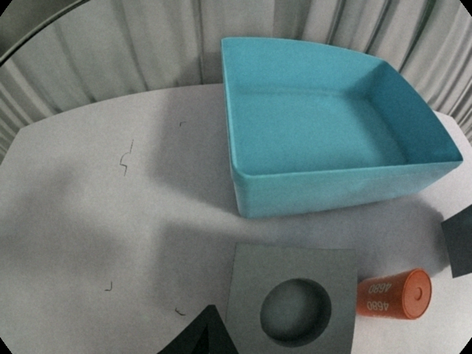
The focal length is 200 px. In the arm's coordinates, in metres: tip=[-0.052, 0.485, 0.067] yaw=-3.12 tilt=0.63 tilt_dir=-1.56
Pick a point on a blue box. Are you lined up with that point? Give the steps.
Blue box: pixel (299, 91)
Where the gripper would land if lowered vertically: (223, 298)
Gap right in the image ≈ 0.132 m
Gap up in the image ≈ 0.326 m
Image right, in the arm's axes = (cos(yaw), sin(yaw)) = (cos(-3.12), sin(-3.12)) = (-1.000, -0.022)
Image up, in the arm's axes = (-sin(yaw), cos(yaw)) = (0.022, -1.000)
Move = gap right × image right + gap up × image up = 0.132 × (-1.000, -0.022) + 0.326 × (0.022, -1.000) = (-0.125, -0.329) m
New position = tip + move = (-0.052, 0.485) + (-0.125, -0.329) = (-0.177, 0.156) m
Length of the move = √((-0.125)² + (-0.329)²) = 0.352 m
Lined up (within 0.02 m)? 0.352 ≥ 0.02, so no
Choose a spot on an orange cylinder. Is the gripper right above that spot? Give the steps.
Orange cylinder: pixel (372, 301)
Where the gripper would land if lowered vertically: (223, 298)
Gap right in the image ≈ 0.142 m
Gap up in the image ≈ -0.019 m
Image right, in the arm's axes = (cos(yaw), sin(yaw)) = (cos(-3.12), sin(-3.12)) = (-1.000, -0.022)
Image up, in the arm's axes = (-sin(yaw), cos(yaw)) = (0.022, -1.000)
Move = gap right × image right + gap up × image up = 0.142 × (-1.000, -0.022) + (-0.019) × (0.022, -1.000) = (-0.142, 0.016) m
New position = tip + move = (-0.052, 0.485) + (-0.142, 0.016) = (-0.194, 0.501) m
Length of the move = √((-0.142)² + 0.016²) = 0.143 m
Lined up (within 0.02 m)? 0.143 ≥ 0.02, so no
